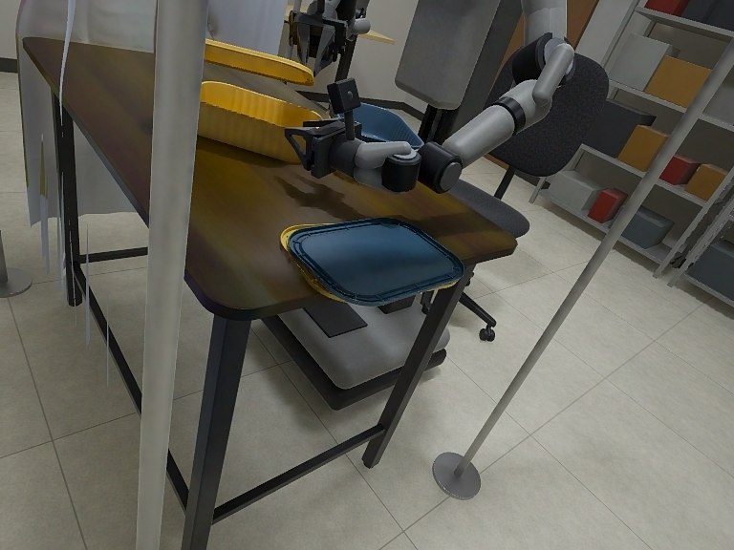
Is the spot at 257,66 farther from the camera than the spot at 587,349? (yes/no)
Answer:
No
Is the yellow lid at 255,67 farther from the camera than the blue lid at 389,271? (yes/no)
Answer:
Yes
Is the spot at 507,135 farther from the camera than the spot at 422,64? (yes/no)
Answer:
No
